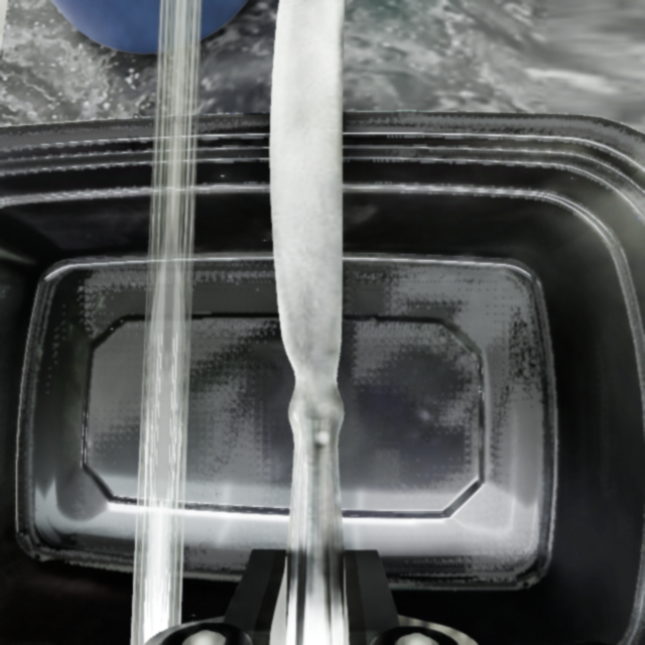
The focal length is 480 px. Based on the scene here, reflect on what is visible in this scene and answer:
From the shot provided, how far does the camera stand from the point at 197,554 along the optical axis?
0.160 m

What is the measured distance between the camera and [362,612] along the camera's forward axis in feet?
0.235

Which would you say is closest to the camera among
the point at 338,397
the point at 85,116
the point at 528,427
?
the point at 338,397

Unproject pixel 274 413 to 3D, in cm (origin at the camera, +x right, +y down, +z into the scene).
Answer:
(-1.6, 3.1, 16.1)

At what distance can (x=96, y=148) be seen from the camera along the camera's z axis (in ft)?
0.417

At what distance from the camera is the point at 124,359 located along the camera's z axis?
0.552ft

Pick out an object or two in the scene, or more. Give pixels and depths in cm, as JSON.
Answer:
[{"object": "steel knife", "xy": [296, 97], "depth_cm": 11.0}, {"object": "clear straw", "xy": [159, 613], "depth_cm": 10.1}]

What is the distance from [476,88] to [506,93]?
0.011m

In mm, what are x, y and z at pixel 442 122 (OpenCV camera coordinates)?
(30, -49, 117)

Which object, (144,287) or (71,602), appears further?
(144,287)

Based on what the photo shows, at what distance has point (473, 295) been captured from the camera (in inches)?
6.39

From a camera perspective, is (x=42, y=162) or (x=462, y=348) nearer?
(x=42, y=162)

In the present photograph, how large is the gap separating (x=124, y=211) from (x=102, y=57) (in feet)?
0.278

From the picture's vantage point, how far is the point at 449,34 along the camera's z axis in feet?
0.575

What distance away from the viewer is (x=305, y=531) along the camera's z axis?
96 millimetres

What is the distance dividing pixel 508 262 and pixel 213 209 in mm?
99

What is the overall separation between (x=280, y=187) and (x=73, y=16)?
12.9 centimetres

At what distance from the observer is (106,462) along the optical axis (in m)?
0.165
